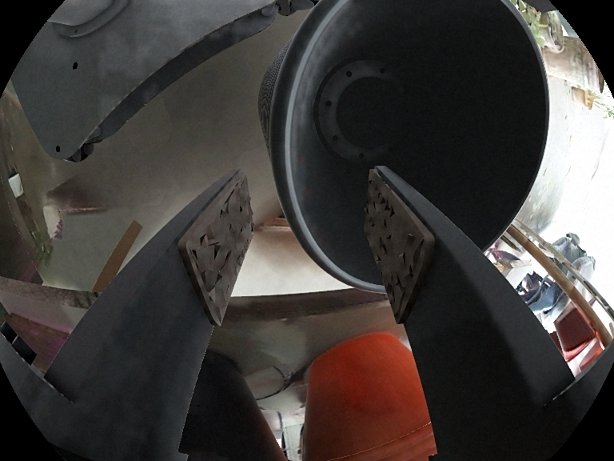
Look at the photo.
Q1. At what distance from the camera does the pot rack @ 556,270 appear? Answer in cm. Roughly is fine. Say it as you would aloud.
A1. Thirty-seven centimetres.

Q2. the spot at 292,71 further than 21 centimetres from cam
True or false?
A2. False.

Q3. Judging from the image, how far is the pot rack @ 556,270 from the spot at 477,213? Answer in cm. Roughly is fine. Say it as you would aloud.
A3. Fifty-four centimetres.

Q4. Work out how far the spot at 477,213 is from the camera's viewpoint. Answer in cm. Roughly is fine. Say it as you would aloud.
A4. Twenty-four centimetres.

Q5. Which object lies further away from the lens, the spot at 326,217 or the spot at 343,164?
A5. The spot at 343,164.

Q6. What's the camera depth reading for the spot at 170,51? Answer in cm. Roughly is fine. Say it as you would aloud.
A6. Twenty centimetres.

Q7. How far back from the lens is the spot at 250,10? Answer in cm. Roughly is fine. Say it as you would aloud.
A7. Twenty centimetres.

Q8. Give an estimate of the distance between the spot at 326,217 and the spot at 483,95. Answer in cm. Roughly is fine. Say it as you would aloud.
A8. Twenty-five centimetres.

